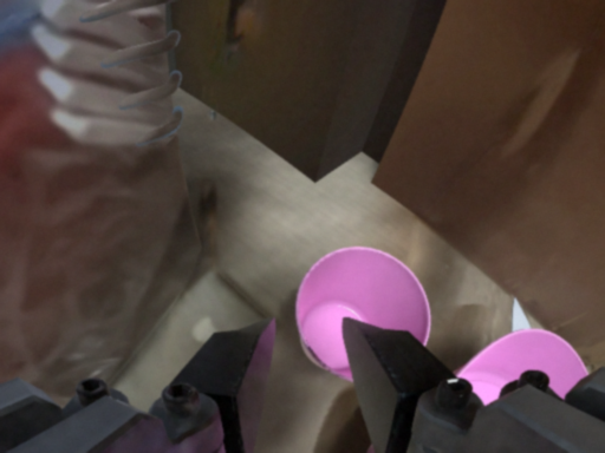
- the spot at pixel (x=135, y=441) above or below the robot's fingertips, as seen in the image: Below.
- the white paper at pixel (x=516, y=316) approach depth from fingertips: 12.2 centimeters.
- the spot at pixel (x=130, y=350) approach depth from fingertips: 5.7 centimeters.
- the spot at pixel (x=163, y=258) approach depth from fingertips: 6.0 centimeters.
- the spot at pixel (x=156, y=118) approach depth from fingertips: 0.6 centimeters.
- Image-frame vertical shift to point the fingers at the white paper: Down.
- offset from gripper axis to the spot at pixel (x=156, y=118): Left by 7.0 centimeters, up by 8.7 centimeters.
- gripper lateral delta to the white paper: Right by 24.2 centimeters.
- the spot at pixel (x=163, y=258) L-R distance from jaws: Left by 9.3 centimeters.
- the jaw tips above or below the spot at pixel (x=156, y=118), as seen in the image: Below.
